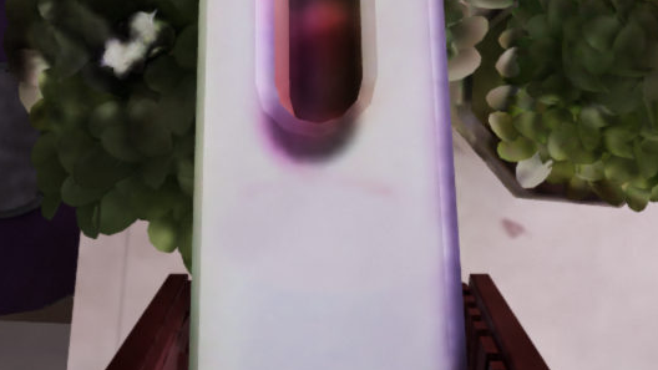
The approach-axis offset between the TCP and the small potted plant @ (x=624, y=95) is 0.221m.
The gripper is lined up with the small potted plant @ (x=624, y=95) once it moves 0.184m right and 0.001m up.
